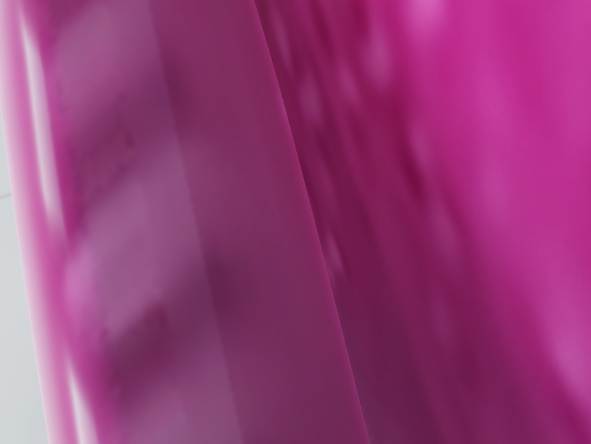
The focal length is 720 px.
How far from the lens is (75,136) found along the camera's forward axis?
7.0cm

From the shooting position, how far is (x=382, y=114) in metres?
0.075

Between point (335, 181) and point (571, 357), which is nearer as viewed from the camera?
point (571, 357)

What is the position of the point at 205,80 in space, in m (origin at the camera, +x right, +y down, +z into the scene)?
(-0.009, -0.014, 0.072)

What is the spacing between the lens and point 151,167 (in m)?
0.068

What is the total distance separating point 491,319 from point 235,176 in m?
0.028

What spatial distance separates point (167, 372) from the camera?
0.064 meters

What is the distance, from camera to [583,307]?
0.172 ft

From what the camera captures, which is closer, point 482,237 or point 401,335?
point 482,237

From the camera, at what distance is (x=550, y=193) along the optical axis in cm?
5.2

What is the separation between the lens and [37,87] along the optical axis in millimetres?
73

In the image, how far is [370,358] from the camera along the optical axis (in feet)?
0.329

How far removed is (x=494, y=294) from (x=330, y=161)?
3.5 centimetres

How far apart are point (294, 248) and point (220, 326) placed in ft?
0.039

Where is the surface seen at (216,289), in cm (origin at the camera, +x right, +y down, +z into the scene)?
(-0.7, 0.6, 6.6)

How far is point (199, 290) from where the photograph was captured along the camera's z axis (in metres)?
0.065

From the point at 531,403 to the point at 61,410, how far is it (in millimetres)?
44

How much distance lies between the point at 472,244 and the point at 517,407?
0.016 metres

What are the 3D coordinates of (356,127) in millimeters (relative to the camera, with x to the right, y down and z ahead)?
(7, -11, 83)
